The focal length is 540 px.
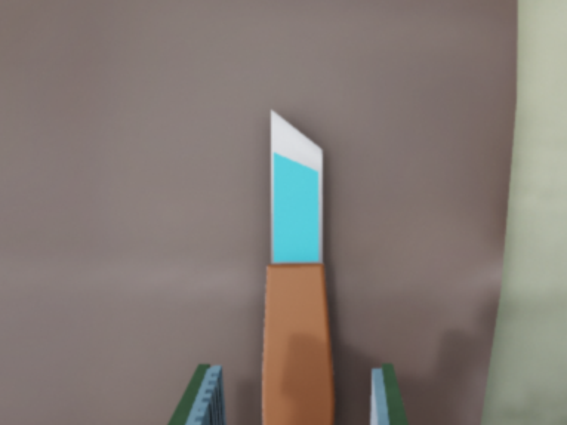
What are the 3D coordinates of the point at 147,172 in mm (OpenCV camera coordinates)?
(-55, -16, 231)

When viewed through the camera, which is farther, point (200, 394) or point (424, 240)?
point (424, 240)

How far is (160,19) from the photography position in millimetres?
233

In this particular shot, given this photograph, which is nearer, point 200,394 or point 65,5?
point 200,394

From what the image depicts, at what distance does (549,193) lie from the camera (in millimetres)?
220

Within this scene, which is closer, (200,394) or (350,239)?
(200,394)

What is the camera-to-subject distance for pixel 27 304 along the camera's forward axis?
0.234m

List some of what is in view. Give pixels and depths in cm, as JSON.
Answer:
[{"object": "brown-handled knife", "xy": [305, 400], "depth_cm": 21.3}]

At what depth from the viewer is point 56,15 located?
23.7 cm

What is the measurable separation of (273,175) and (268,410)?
93 millimetres

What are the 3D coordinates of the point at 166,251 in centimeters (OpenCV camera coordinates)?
(-4.7, 1.6, 23.0)

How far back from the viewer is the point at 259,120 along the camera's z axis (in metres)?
0.227

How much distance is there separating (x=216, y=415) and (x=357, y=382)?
0.076m

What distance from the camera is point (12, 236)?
0.236m

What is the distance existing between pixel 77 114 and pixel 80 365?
10.3 cm

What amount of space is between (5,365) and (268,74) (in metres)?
0.161

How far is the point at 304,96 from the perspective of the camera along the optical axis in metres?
0.226

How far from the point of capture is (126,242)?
231 millimetres
